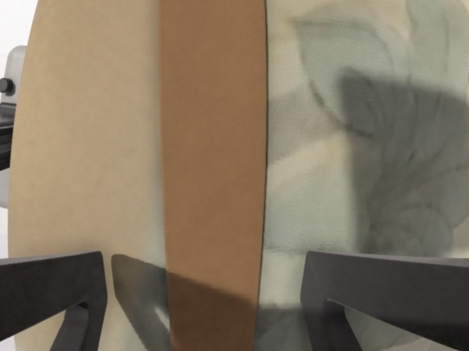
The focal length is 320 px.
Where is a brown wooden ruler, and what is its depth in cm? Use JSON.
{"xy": [226, 30], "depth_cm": 6.5}
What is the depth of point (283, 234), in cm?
8.2
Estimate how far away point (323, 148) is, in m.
0.075
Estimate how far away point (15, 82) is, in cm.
71.5
